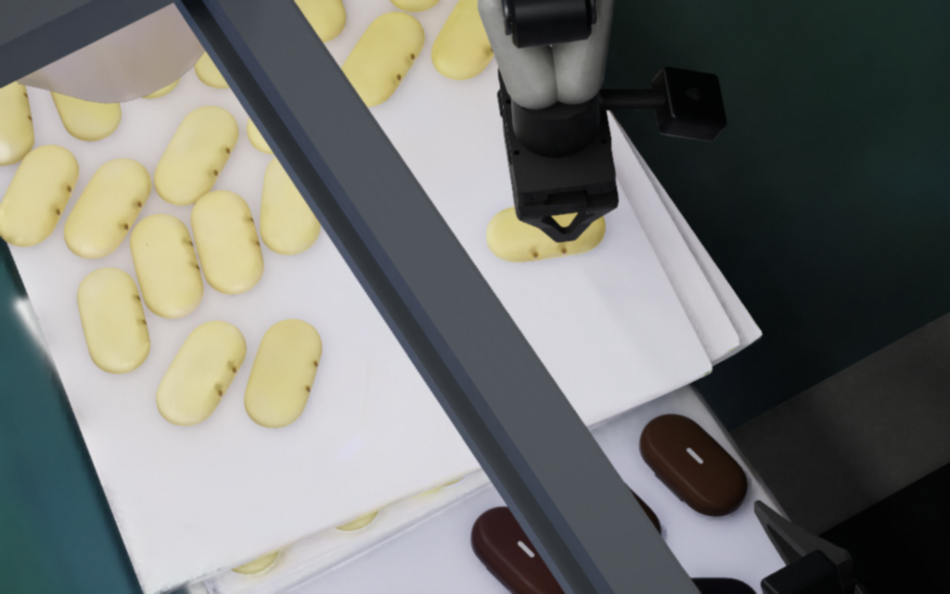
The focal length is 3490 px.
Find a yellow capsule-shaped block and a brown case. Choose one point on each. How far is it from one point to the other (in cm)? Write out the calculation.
Yellow capsule-shaped block: pixel (100, 294), depth ≈ 236.7 cm
Brown case: pixel (689, 472), depth ≈ 230.3 cm
Offset across the image ≈ 41.2 cm
Depth offset = 236.7 − 230.3 = 6.4 cm
Total distance = √(offset across the image² + depth offset²) = √(41.2² + 6.4²) = 41.7 cm
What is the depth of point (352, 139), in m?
1.660
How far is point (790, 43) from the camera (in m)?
3.435
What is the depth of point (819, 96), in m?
3.402
